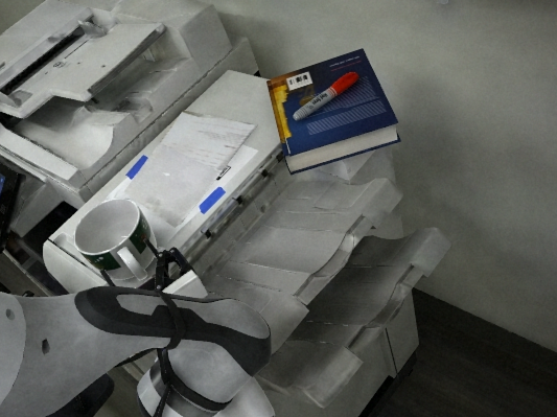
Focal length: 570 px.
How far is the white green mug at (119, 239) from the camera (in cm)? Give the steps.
Actual span ~ 13.9 cm
Edge pixels: (89, 210), (147, 267)
Apparent span = sqrt((147 - 89)**2 + (267 - 210)**2) = 81 px
Distance = focal length * actual span / apparent span = 570 * 13.9 / 81 = 97.8 cm
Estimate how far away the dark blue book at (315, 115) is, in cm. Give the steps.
Actual span ~ 19.1 cm
Edge pixels: (277, 127), (384, 94)
Apparent span = sqrt((384 - 277)**2 + (127 - 94)**2) = 112 px
Distance = focal length * actual span / apparent span = 570 * 19.1 / 112 = 97.2 cm
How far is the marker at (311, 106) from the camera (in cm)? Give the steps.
Actual span ~ 9.0 cm
Edge pixels: (293, 119), (335, 90)
Apparent span = sqrt((335 - 293)**2 + (119 - 90)**2) = 51 px
Distance = focal length * actual span / apparent span = 570 * 9.0 / 51 = 100.6 cm
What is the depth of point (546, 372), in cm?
162.7
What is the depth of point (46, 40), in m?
1.327
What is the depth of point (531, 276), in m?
1.388
